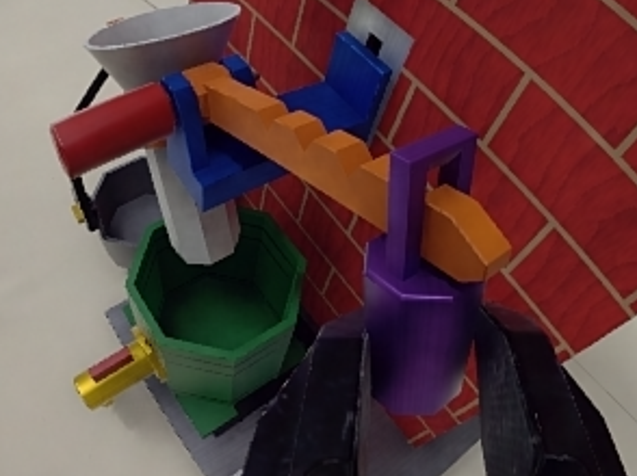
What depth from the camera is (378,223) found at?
79 millimetres

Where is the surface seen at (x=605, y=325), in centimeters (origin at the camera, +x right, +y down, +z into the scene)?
(6.8, 2.0, 10.5)

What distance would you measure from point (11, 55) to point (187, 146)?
0.311 m

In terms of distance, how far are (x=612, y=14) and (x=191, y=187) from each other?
102 millimetres

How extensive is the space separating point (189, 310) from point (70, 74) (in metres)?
0.208

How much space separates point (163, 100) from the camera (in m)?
0.108

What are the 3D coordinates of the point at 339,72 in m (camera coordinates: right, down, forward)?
(0.005, -0.048, 0.142)

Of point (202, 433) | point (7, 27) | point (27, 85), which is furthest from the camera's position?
point (7, 27)

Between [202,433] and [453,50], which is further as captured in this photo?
[202,433]

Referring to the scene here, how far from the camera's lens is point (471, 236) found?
0.211 ft

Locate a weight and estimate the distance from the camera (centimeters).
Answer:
[425, 379], 8.2 centimeters

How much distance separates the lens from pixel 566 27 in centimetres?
8.5

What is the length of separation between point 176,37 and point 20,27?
335 mm

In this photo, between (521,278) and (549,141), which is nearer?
(549,141)

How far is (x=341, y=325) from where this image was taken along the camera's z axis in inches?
3.37

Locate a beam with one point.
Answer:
(237, 104)

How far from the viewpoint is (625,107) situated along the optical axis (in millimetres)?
82

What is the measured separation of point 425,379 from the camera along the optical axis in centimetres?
8.2

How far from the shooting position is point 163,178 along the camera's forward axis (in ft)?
0.474
